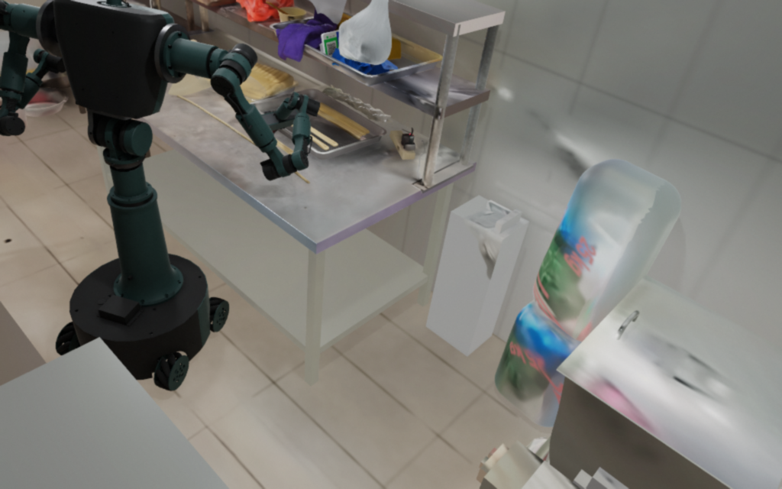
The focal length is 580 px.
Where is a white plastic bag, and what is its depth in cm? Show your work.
Pixel: (373, 24)
Edge pixels: (365, 8), (365, 63)
Size in pixels = 63 - 8 = 55 px
Real size: about 17.1 cm
Distance = focal length * real size / size in pixels = 580 * 17.1 / 55 = 180.3 cm
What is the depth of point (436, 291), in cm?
245.9
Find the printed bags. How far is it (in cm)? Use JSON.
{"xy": [610, 229], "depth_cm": 172.4}
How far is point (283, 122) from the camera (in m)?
2.107
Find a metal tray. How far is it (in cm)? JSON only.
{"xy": [416, 62], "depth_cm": 219.6}
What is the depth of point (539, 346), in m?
2.039
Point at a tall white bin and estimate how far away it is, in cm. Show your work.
Pixel: (456, 303)
Edge pixels: (439, 264), (507, 287)
Size in pixels = sqrt((507 - 439)^2 + (287 - 264)^2) = 72 px
Real size: about 30.5 cm
Distance = focal length * real size / size in pixels = 580 * 30.5 / 72 = 245.7 cm
